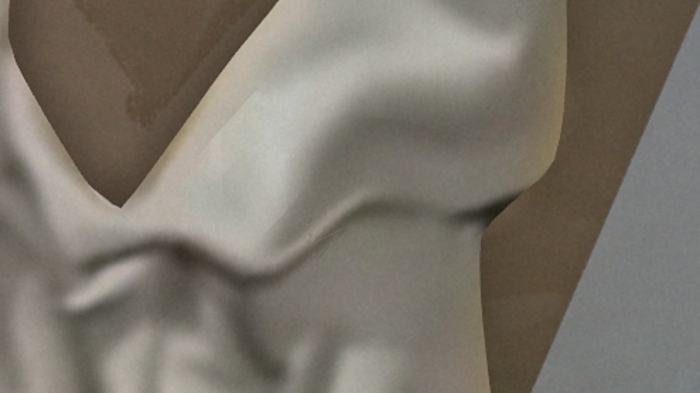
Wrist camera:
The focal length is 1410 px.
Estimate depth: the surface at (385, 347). ~147 mm
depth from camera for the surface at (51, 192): ~136 mm
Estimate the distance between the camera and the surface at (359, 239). ~139 mm
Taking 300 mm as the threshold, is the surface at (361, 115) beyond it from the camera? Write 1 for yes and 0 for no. 0
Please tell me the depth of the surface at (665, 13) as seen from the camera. ~149 mm
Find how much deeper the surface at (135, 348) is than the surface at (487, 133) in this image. ~21 mm
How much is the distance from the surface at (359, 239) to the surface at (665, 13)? ~41 mm
